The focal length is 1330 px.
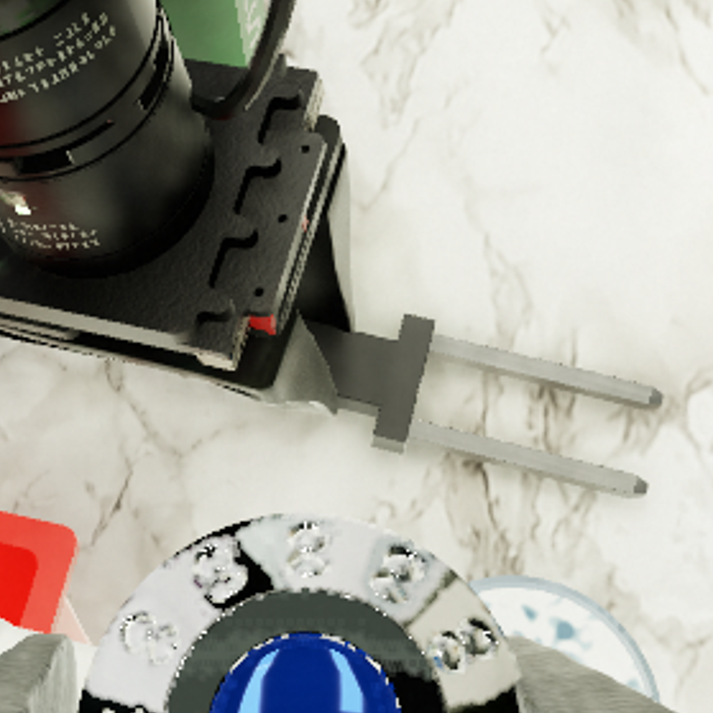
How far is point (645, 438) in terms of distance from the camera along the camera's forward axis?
40.3cm

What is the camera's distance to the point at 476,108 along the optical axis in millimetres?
446

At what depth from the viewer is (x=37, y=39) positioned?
23.1cm

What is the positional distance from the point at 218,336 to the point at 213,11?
11.8cm

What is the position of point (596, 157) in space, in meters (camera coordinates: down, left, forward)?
(-0.065, -0.078, 0.438)

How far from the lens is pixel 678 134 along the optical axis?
17.34 inches

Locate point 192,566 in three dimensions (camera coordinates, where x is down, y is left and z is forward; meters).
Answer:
(0.018, 0.014, 0.115)

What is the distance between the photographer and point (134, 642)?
112 mm

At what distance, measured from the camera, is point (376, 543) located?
0.117 m

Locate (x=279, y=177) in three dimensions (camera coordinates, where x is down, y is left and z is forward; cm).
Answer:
(-4.4, 1.9, 32.4)

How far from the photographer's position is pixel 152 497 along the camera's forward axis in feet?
1.307

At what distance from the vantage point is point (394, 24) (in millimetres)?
459

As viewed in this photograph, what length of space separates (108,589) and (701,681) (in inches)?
6.62

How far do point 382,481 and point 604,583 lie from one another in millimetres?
69

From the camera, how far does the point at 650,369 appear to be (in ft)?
1.347
